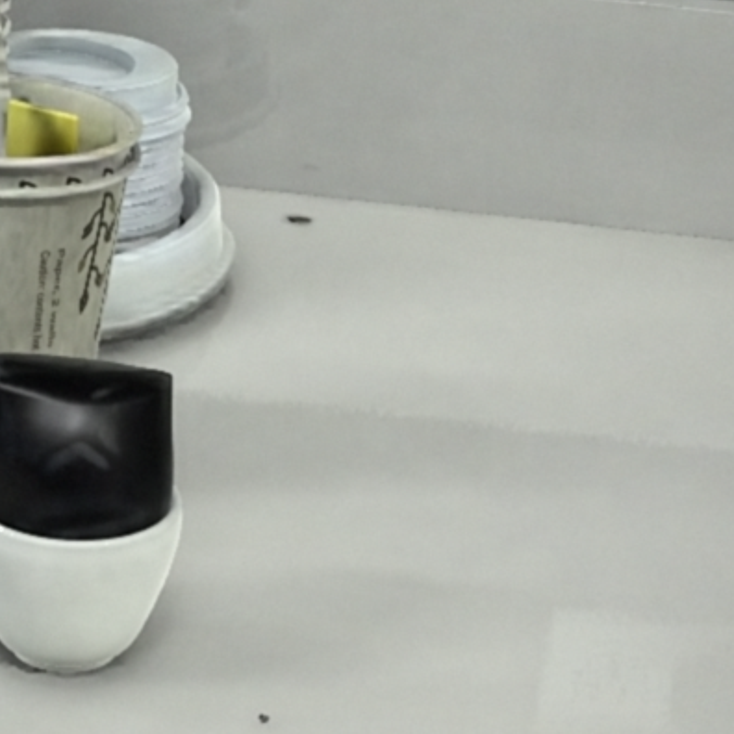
Camera distance of the small white mug at pixel column 50, row 579?
66.5 cm
Which sits closer to the camera, the surface at column 280, row 102 or the surface at column 156, row 280, in this frame?
the surface at column 156, row 280
Find the depth of the surface at column 443, row 240.
105.7 cm
What depth does the camera see the surface at column 258, row 39 at?
106.7 cm
Does the camera see the surface at column 253, row 25 at a greater distance than the surface at column 419, row 486? Reply YES or NO.
YES
What's the as-the-crow-flies distance from the surface at column 253, row 25 to the small white mug at pixel column 50, row 579?
45.1 cm
What is the depth value of the surface at column 379, row 34?
106.3 cm
